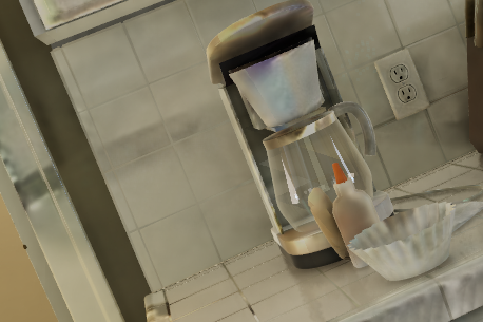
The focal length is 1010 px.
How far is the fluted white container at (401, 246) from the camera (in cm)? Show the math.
Actual span ≈ 11.8 cm
Endpoints: (364, 262), (453, 225)
Span in the image = √((453 − 364)² + (262 − 225)²) = 96 px
Depth = focal length × actual span ÷ span in the image = 1010 × 11.8 ÷ 96 = 124.1 cm
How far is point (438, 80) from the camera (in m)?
1.814
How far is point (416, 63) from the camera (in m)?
1.805
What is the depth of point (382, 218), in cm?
146.0
